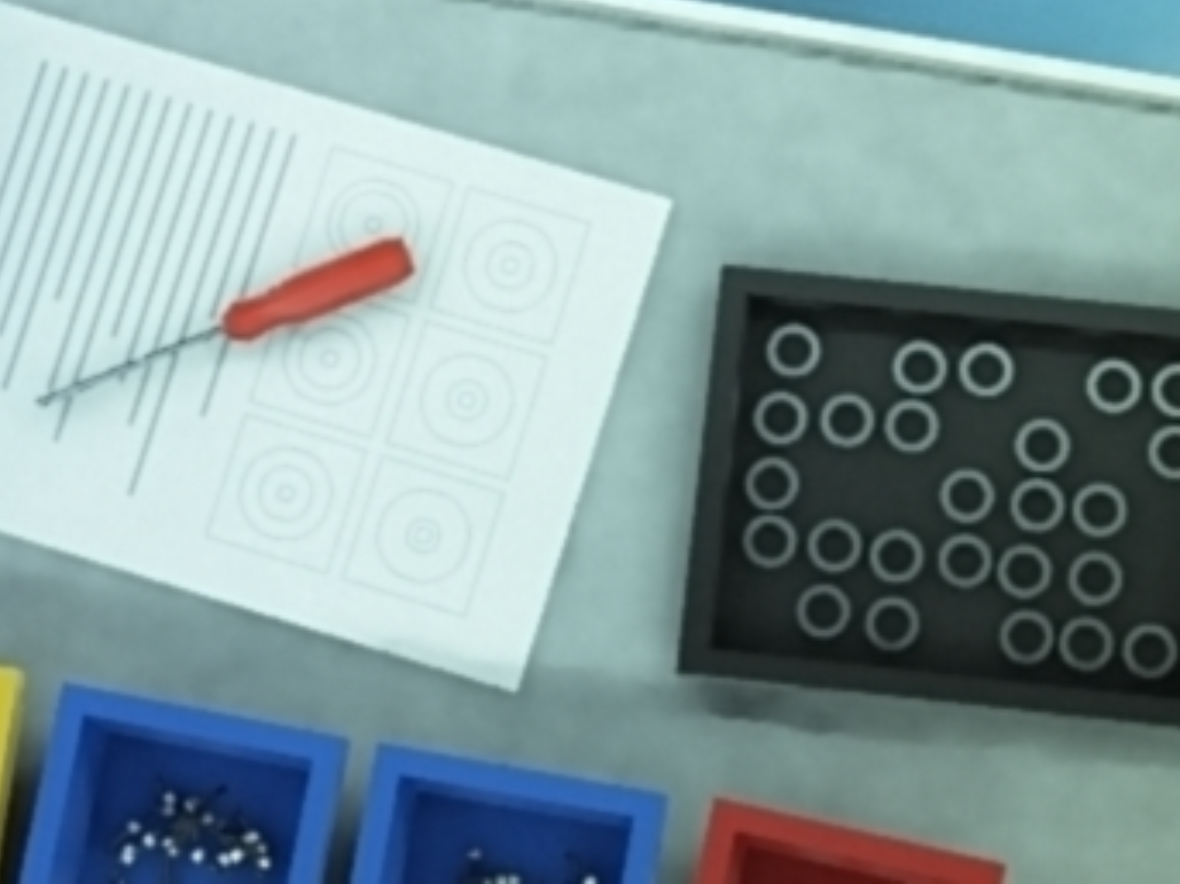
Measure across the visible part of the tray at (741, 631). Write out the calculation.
True size ≈ 16.7 cm
Opposite edges: (948, 704), (993, 289)
Apparent size = sqrt((993 - 948)^2 + (704 - 289)^2) = 417 px
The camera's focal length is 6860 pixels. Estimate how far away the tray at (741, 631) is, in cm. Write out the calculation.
Depth = focal length * true size / apparent size = 6860 * 16.7 / 417 = 274.7 cm
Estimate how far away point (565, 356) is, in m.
2.787
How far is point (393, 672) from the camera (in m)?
2.770
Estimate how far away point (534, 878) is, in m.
2.739
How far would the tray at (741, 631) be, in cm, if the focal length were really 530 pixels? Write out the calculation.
Depth = focal length * true size / apparent size = 530 * 16.7 / 417 = 21.2 cm
